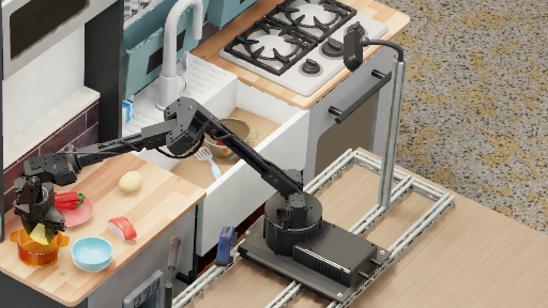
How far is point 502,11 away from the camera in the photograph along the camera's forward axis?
17.937 feet

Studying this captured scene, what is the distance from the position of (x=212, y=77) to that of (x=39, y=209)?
64.1cm

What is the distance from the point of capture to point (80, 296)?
378.7cm

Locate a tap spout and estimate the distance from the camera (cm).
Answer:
(169,32), 410.4 cm

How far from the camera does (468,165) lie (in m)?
4.983

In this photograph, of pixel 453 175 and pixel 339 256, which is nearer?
pixel 339 256

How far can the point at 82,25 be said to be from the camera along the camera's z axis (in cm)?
397.5

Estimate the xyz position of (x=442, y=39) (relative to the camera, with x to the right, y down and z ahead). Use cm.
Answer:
(40.7, -27.8, 536.0)

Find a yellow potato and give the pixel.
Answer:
(130, 183)

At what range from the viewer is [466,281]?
152.31 inches

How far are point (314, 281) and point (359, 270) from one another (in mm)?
80

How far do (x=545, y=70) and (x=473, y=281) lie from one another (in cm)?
150.7

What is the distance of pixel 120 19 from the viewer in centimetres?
391.9

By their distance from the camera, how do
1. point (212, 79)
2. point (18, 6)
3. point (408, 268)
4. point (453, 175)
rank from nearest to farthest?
point (18, 6), point (408, 268), point (212, 79), point (453, 175)

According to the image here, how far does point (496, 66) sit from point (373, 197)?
4.358 feet

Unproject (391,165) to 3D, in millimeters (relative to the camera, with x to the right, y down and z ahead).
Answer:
(207, 20, 3928)

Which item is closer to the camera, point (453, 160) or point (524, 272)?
point (524, 272)

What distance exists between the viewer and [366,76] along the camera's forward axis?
14.520 feet

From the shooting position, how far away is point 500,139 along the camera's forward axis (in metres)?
5.064

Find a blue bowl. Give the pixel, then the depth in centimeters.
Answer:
(92, 247), 387.6 centimeters
